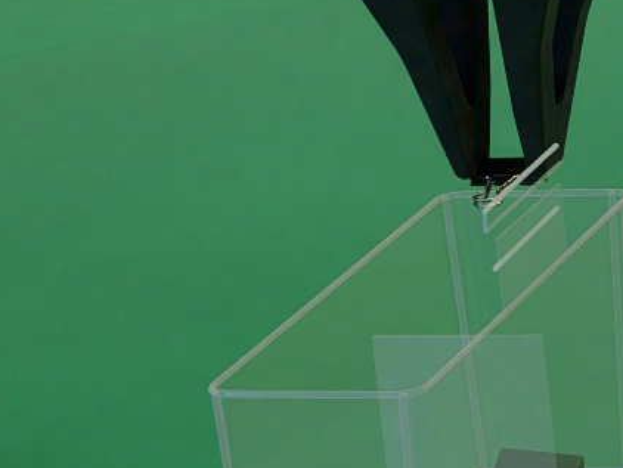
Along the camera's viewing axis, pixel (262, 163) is 1.28 m out.
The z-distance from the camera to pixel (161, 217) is 1.22 m.
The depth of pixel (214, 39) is 1.46 m.
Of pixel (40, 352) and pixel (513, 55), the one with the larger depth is pixel (40, 352).
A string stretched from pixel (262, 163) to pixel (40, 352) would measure 0.19 m.
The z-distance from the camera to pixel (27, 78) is 1.43 m.
